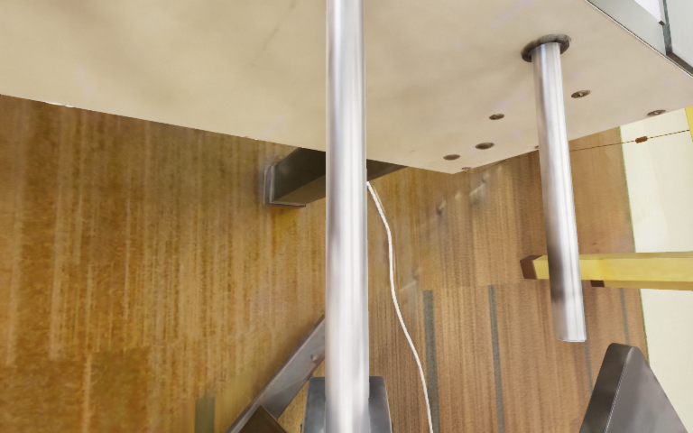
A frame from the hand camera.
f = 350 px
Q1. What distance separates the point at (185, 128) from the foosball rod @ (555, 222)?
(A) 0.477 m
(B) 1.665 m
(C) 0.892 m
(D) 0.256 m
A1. C

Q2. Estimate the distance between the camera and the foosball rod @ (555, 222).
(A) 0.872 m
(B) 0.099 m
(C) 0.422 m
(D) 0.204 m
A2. D

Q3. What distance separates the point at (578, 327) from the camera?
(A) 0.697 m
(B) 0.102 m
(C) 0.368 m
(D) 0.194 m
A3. D

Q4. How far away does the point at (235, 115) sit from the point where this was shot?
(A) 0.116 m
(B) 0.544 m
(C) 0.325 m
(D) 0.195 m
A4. C

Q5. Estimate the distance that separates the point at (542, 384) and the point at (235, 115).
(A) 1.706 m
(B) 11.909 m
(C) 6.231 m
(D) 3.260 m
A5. A

